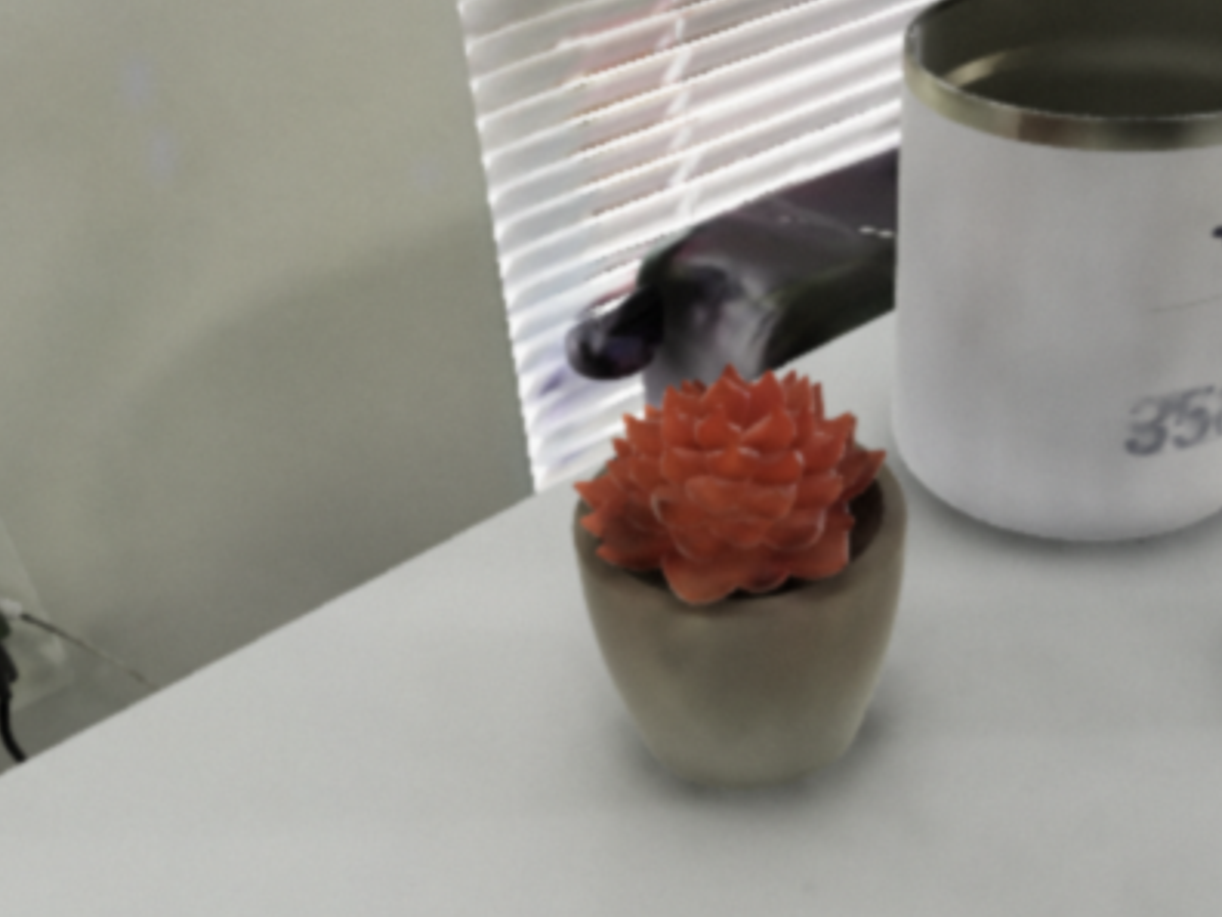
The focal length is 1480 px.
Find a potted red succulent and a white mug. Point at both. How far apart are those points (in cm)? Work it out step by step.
Potted red succulent: at (748, 514), depth ≈ 25.1 cm
White mug: at (1192, 174), depth ≈ 27.3 cm
Difference across the image ≈ 10.6 cm
Depth difference = 27.3 - 25.1 = 2.2 cm
Distance = √(difference across the image² + depth difference²) = √(10.6² + 2.2²) = 10.8 cm
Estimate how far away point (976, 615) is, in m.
0.321
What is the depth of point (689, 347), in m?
0.868
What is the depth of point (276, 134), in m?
0.688
